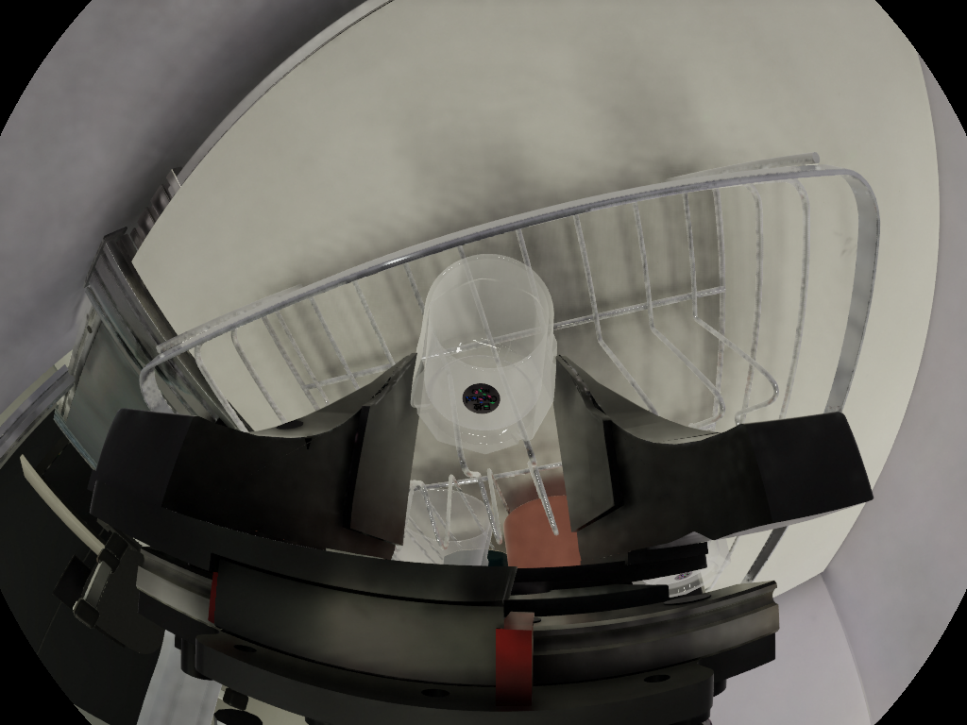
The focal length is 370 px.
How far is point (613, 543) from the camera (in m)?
0.08
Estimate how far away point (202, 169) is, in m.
0.17
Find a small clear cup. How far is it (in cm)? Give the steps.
Position in the image: (489, 311)
Edges: (417, 344), (556, 362)
Size in pixels = √((556 − 417)² + (362 − 344)²) = 140 px
Physical size ≈ 5.1 cm
Distance from the camera = focal length × physical size / size in pixels = 370 × 5.1 / 140 = 13.5 cm
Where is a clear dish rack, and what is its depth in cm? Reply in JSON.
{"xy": [252, 311], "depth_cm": 10.1}
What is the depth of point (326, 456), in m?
0.07
